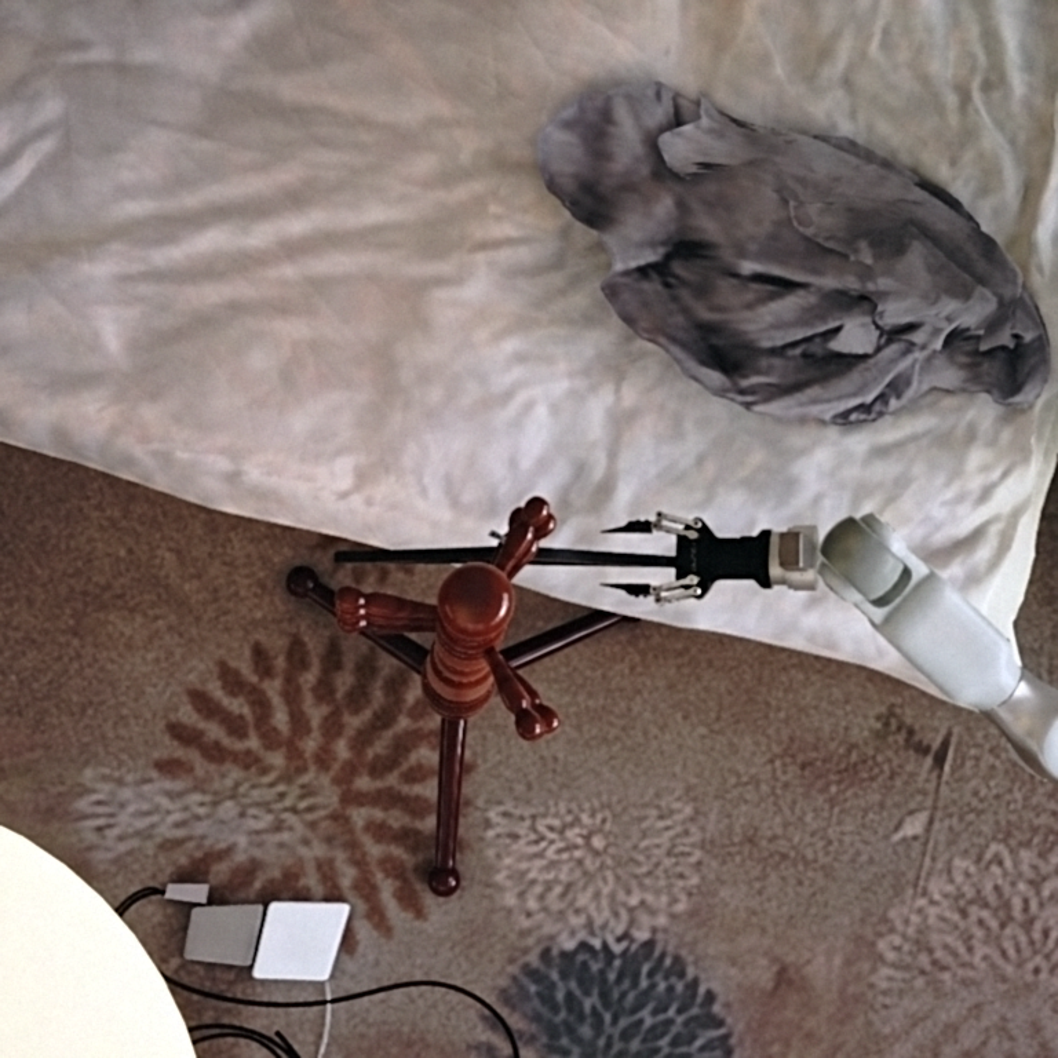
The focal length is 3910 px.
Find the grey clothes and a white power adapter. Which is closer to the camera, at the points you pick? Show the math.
Grey clothes: at (740, 244), depth ≈ 506.9 cm
White power adapter: at (287, 925), depth ≈ 563.2 cm
Depths: 506.9 < 563.2
Closer: grey clothes
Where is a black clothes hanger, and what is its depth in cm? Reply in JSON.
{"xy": [397, 557], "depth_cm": 453.5}
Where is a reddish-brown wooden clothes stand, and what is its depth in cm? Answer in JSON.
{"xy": [466, 623], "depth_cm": 393.9}
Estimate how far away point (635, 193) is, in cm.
511.8
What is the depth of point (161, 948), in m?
5.677
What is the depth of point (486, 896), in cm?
568.0
